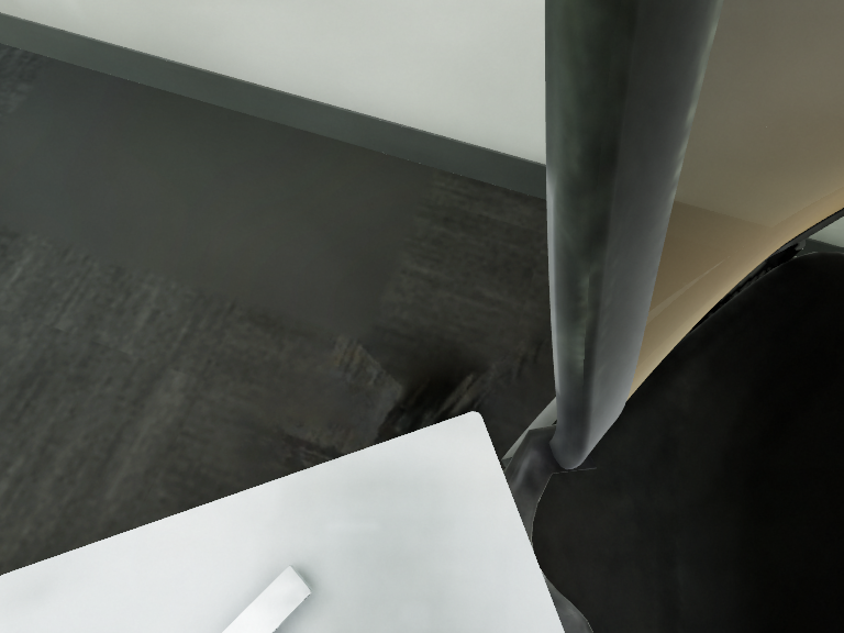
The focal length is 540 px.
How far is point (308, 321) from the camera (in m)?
1.009
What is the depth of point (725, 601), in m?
0.423
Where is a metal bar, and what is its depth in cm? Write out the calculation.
Position in the image: (258, 621)
Edges: (256, 597), (281, 623)
Apparent size = sqrt((281 - 256)^2 + (623 - 597)^2) = 36 px
Actual size ≈ 1.0 cm
Distance = focal length * actual size / apparent size = 540 * 1.0 / 36 = 15.0 cm
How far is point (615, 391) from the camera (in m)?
0.190
